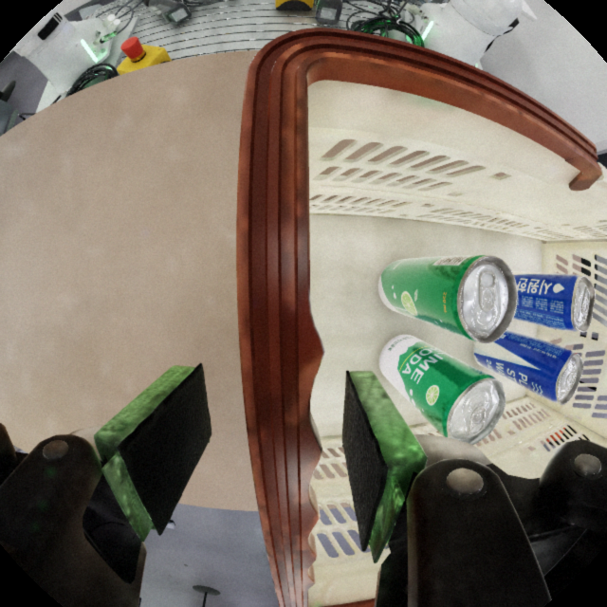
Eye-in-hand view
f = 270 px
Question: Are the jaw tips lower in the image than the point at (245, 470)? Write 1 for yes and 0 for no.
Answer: 0

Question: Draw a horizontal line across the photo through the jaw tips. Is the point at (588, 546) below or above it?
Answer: Below

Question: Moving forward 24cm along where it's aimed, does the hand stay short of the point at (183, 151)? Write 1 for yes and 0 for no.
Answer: 0

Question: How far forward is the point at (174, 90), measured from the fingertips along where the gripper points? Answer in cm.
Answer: 18.4cm

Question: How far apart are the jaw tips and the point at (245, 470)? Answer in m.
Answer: 0.285m

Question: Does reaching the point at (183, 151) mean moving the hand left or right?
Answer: Left

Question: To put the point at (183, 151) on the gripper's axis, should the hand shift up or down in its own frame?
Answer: Up

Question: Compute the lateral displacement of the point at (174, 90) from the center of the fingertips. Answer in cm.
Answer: Left: 14.5cm

